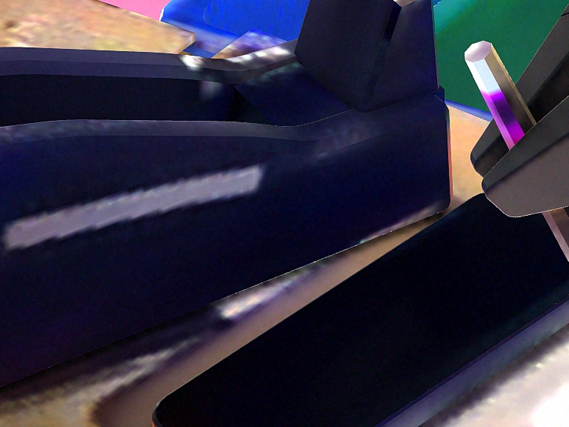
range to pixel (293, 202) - 0.538 m
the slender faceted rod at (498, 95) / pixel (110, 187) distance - 0.214 m
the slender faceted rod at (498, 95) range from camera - 0.305 m
